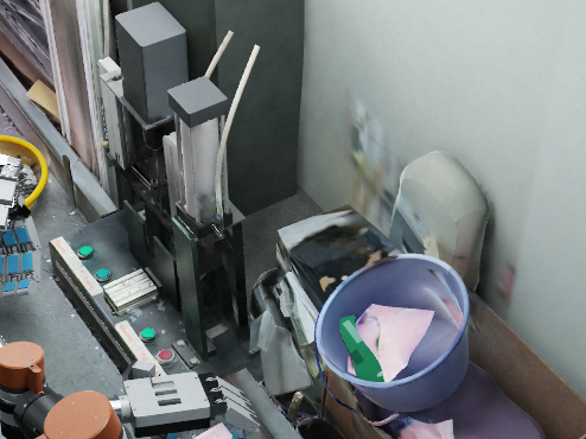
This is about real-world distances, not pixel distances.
As the crow flies, the spot at (76, 263) to the spot at (445, 380) is 76 cm.
The camera sees the spot at (445, 380) at a depth of 186 cm.
The distance between the lens and the spot at (7, 309) is 229 cm.
The 3D distance between the spot at (287, 268) and the spot at (204, 150) comes to 39 cm.
The spot at (69, 287) lies at a distance from the spot at (584, 249) of about 99 cm.
